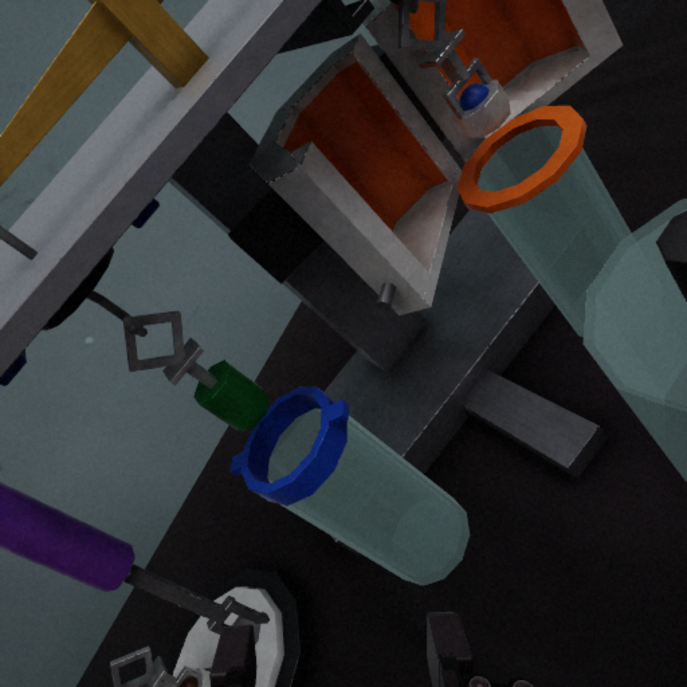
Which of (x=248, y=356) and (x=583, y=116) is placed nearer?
(x=583, y=116)

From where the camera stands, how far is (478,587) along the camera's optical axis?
28.0cm

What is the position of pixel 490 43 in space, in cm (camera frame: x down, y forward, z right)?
(-14.3, 29.5, 7.0)

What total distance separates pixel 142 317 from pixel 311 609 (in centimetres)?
20.5

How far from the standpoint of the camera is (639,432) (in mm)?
273

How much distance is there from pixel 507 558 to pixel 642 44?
1.217 ft

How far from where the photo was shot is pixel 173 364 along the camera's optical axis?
218 mm

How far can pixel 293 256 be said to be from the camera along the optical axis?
257mm

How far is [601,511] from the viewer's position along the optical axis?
263 mm

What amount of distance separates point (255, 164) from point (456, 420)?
174mm

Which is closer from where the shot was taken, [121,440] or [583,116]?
[583,116]

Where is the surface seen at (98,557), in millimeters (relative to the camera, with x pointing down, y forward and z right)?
(71, 206, -82)

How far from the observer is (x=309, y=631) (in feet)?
1.076

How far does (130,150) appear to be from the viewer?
185 millimetres

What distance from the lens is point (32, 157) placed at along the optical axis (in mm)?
619

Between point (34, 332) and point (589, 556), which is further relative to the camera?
point (589, 556)

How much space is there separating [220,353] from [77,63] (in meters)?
0.595
